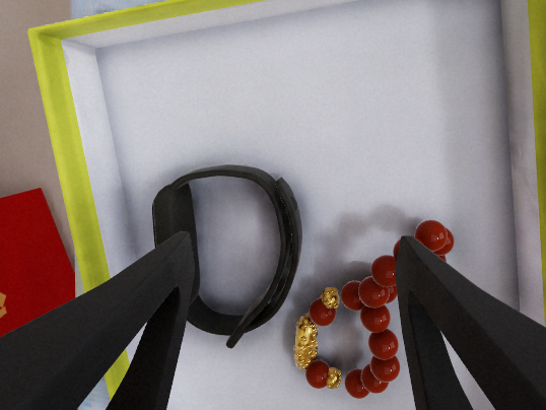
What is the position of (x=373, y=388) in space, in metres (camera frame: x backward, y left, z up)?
(-0.154, -0.037, -0.066)

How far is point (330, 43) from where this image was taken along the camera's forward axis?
14.7 cm

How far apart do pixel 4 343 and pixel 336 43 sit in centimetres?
12.9

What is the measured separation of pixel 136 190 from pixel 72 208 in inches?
1.35

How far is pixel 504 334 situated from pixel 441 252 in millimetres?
82

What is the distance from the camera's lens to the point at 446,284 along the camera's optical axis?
0.081m

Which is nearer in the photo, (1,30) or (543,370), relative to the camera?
(543,370)

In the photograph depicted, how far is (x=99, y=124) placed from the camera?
167 mm

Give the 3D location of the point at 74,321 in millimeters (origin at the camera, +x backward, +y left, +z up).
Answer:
(-70, 31, -18)

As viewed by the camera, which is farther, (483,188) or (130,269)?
(483,188)

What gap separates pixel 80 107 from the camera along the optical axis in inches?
6.13

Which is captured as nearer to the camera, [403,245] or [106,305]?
[106,305]

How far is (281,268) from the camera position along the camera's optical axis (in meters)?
0.156

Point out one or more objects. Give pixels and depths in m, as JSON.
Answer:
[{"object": "black fitness band", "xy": [172, 199], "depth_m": 0.157}, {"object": "red bead bracelet", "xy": [377, 297], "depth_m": 0.139}]

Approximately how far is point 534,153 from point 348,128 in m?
0.061

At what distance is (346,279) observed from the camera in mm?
167

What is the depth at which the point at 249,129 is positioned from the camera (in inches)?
6.35

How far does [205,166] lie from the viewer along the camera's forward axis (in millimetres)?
169
